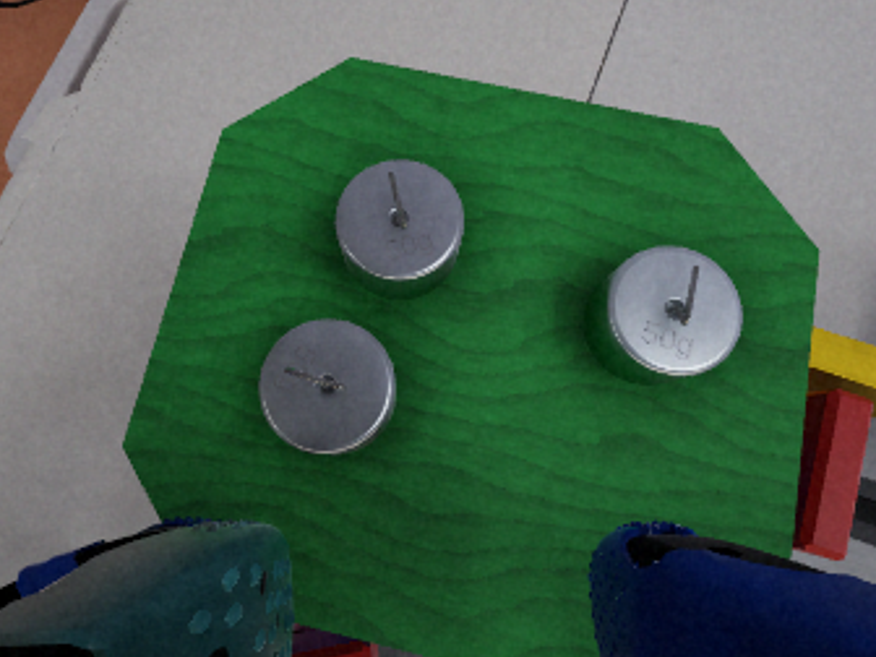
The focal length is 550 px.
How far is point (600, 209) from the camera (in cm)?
11.9
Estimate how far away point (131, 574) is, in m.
0.045
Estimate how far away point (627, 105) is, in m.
0.282
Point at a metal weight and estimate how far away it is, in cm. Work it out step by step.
Position in the image: (629, 329)
Edge pixels: (642, 250), (679, 380)
Apparent span = sqrt((679 - 642)**2 + (380 - 250)**2) = 135 px
Real span ~ 2.4 cm
Depth = focal length * real span / apparent span = 550 * 2.4 / 135 = 9.8 cm
